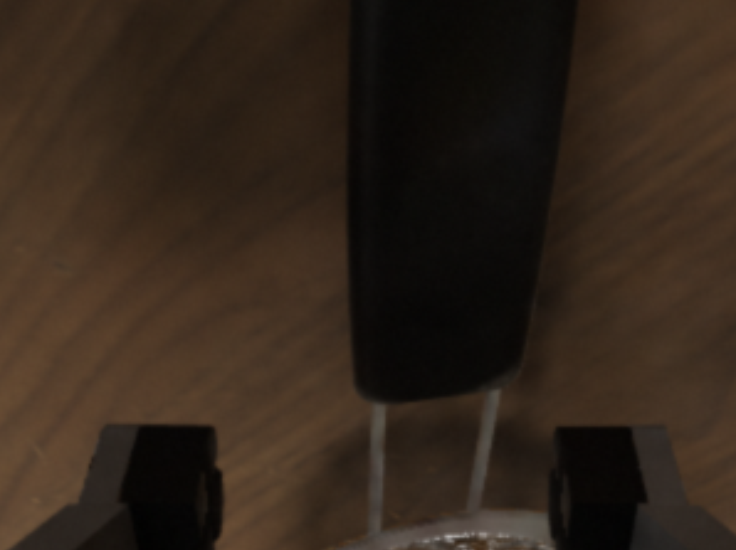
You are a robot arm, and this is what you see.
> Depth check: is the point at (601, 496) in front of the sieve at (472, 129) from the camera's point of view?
yes
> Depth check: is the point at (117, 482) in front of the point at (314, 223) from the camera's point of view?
yes
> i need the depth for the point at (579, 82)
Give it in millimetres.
179
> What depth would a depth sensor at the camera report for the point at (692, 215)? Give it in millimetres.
192
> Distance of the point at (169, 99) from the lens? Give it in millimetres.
197
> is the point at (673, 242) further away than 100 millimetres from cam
yes
